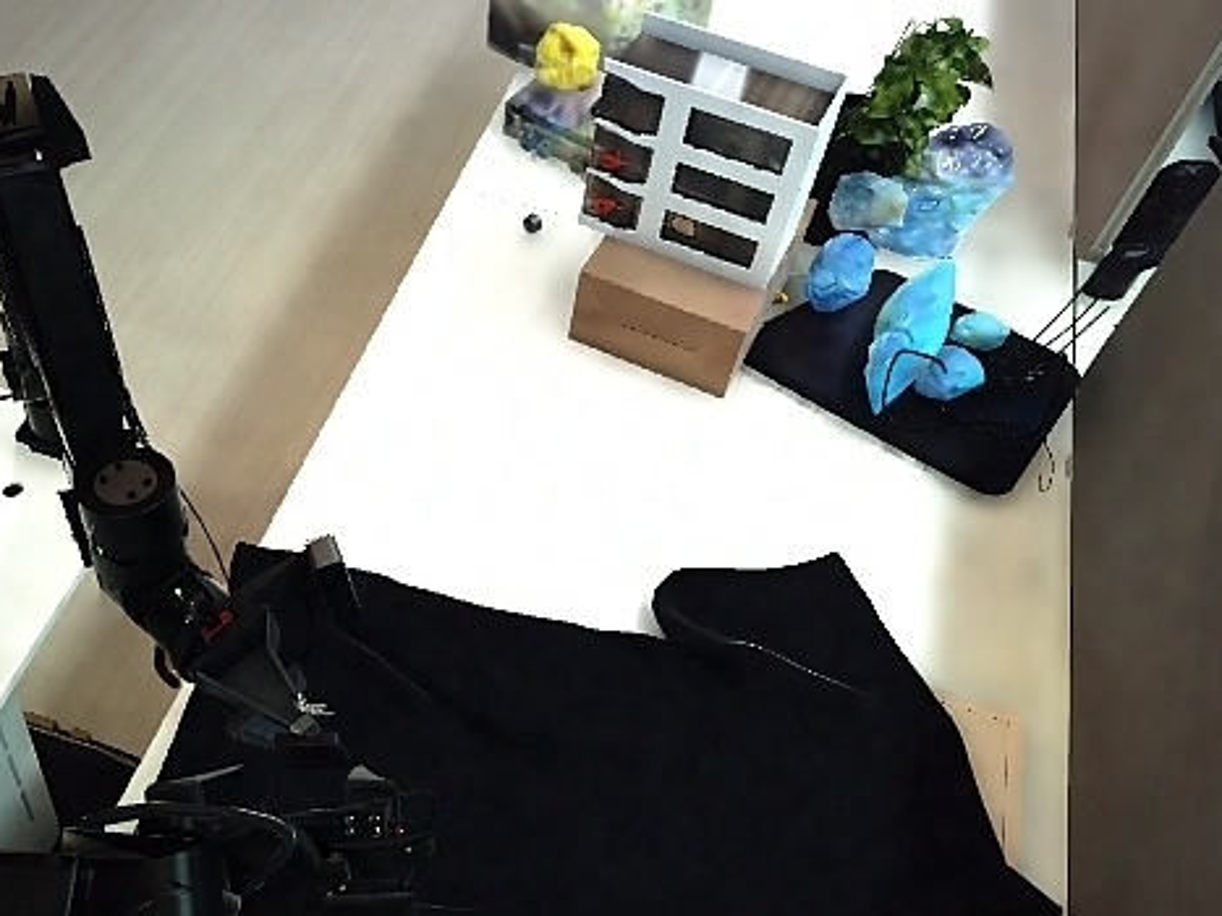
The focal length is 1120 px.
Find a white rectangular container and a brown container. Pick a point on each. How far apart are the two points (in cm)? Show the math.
White rectangular container: at (713, 163), depth ≈ 102.5 cm
Brown container: at (618, 299), depth ≈ 110.6 cm
Offset across the image ≈ 12.7 cm
Depth offset = 110.6 - 102.5 = 8.1 cm
Total distance = √(offset across the image² + depth offset²) = √(12.7² + 8.1²) = 15.1 cm
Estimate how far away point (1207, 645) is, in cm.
74.9
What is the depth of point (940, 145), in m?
1.190
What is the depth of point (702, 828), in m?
0.868
